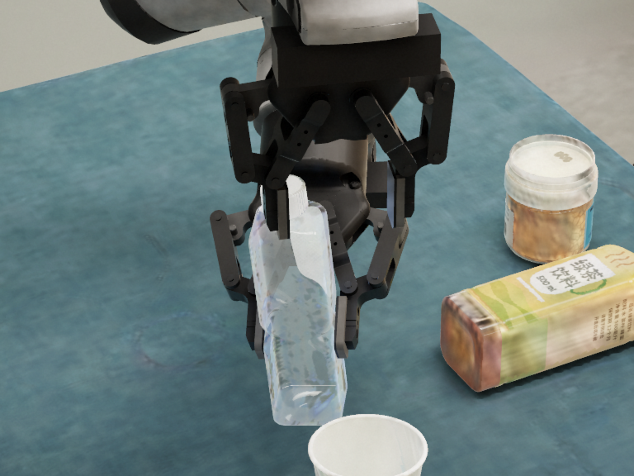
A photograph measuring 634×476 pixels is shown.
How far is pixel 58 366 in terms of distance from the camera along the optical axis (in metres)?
1.62

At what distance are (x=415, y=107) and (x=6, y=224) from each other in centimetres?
38.4

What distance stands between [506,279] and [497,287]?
1.3 cm

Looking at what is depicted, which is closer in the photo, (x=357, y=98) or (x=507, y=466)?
(x=357, y=98)

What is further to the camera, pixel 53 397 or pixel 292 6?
pixel 53 397

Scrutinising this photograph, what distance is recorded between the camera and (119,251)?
68.66 inches

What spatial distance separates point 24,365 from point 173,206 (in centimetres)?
23.8

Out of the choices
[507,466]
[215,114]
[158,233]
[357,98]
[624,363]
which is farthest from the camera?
[215,114]

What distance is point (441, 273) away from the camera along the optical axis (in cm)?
171.5

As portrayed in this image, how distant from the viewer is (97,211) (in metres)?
1.79

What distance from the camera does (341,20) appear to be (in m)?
1.18

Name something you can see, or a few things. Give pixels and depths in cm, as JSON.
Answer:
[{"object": "clear water bottle", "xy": [289, 307], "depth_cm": 143.5}, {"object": "yellow tea bottle", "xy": [558, 322], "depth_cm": 157.7}]

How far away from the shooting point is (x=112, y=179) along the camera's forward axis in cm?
183.5

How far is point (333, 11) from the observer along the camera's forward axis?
1.18 metres

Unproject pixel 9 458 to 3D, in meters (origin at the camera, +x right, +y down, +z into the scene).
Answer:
(-0.213, 0.152, 1.528)

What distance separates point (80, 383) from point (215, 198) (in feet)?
0.87

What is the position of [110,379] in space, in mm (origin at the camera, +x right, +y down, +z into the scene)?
(-150, 103, 1603)

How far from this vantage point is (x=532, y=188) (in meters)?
1.68
